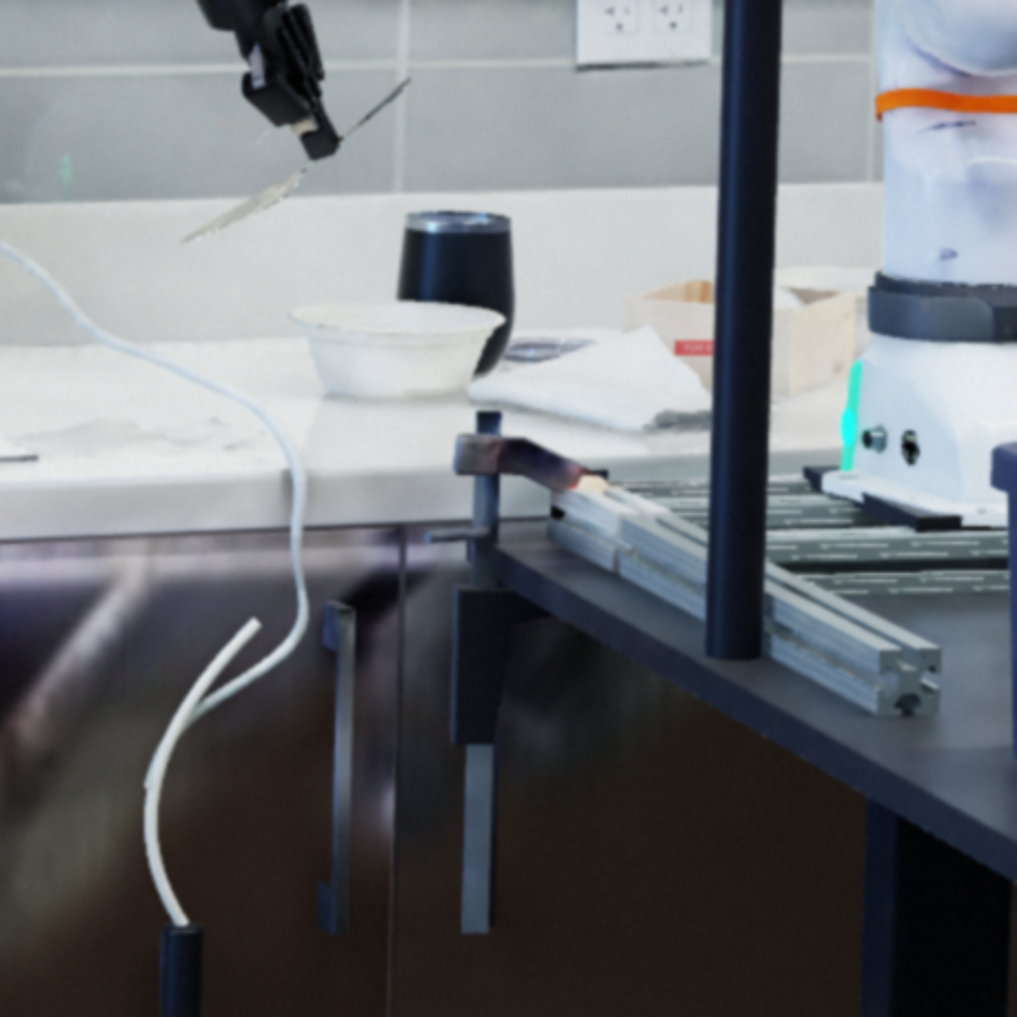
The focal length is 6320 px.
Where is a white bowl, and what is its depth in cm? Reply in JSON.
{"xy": [411, 367], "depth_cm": 446.4}
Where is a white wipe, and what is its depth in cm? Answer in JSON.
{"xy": [622, 400], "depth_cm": 437.7}
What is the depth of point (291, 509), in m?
4.177
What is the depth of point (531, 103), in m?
4.873
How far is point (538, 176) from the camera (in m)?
4.882
